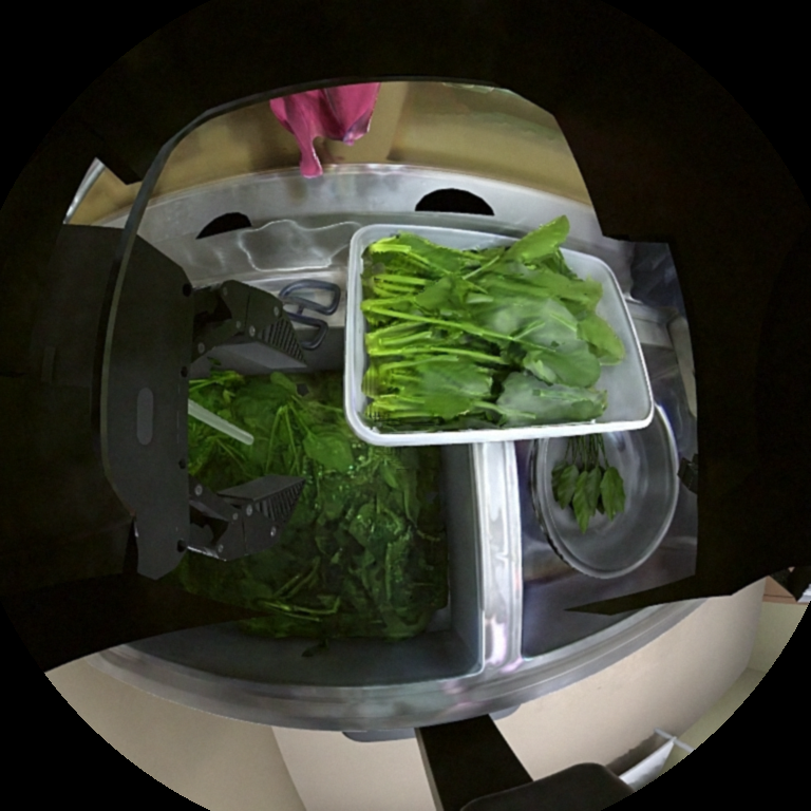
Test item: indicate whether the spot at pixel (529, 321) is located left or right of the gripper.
Right.
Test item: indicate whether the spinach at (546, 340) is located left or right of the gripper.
Right.
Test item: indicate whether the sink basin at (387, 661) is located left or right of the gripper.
Right.
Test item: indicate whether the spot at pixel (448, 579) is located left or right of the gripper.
Right.
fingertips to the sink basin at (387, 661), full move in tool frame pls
5 cm right; 30 cm down; 11 cm forward.
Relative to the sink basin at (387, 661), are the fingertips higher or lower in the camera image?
Higher.
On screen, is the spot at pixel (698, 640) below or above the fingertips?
Below.
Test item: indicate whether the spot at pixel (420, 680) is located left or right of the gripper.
Right.
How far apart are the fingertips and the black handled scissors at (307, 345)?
14 cm.
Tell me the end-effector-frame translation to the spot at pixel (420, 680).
9 cm right; 29 cm down; 7 cm forward.
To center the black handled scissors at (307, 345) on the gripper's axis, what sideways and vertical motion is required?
4 cm left; 8 cm up.
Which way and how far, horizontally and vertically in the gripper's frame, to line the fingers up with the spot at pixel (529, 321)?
18 cm right; 9 cm up.
